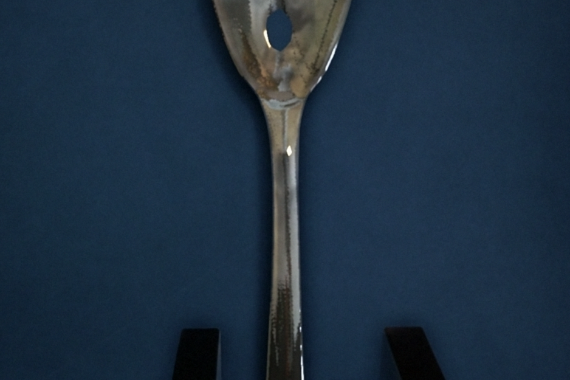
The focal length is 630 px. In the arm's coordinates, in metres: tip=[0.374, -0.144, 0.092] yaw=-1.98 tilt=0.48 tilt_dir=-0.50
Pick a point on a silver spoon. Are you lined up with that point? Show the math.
Silver spoon: pixel (312, 0)
Spot straight below the gripper: (297, 363)
Gap right in the picture ≈ 0.005 m
Gap up in the picture ≈ 0.079 m
Picture right, in the arm's axes = (cos(yaw), sin(yaw)) = (cos(-1.98), sin(-1.98)) = (-0.398, -0.917)
Picture up, in the arm's axes = (-sin(yaw), cos(yaw)) = (0.917, -0.398)
Move = gap right × picture right + gap up × picture up = 0.005 × (-0.398, -0.917) + 0.079 × (0.917, -0.398) = (0.070, -0.036) m
New position = tip + move = (0.374, -0.144) + (0.070, -0.036) = (0.444, -0.180) m
Distance to move = √(0.070² + (-0.036)²) = 0.079 m
Lined up (within 0.02 m)? 0.079 ≥ 0.02, so no
